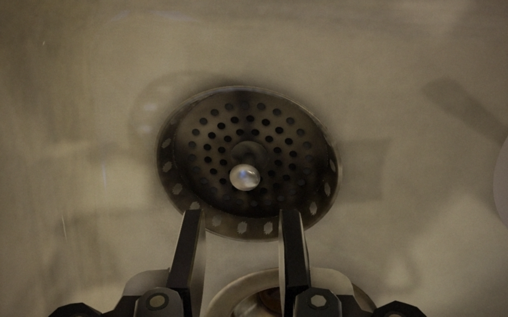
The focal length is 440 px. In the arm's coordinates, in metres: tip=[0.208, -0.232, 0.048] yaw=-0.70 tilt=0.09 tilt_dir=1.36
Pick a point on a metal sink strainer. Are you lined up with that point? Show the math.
Metal sink strainer: pixel (249, 144)
Spot straight below the gripper: (248, 185)
Gap right in the image ≈ 0.000 m
Gap up in the image ≈ 0.012 m
Image right, in the arm's axes = (cos(yaw), sin(yaw)) = (cos(-0.70), sin(-0.70)) = (0.765, -0.644)
Image up, in the arm's axes = (-sin(yaw), cos(yaw)) = (0.644, 0.765)
Move = gap right × image right + gap up × image up = 0.000 × (0.765, -0.644) + 0.012 × (0.644, 0.765) = (0.008, 0.009) m
Goal = tip + move = (0.208, -0.232) + (0.008, 0.009) = (0.216, -0.223) m
Distance to move = √(0.008² + 0.009²) = 0.012 m
Lined up (within 0.02 m)? 0.012 < 0.02, so yes
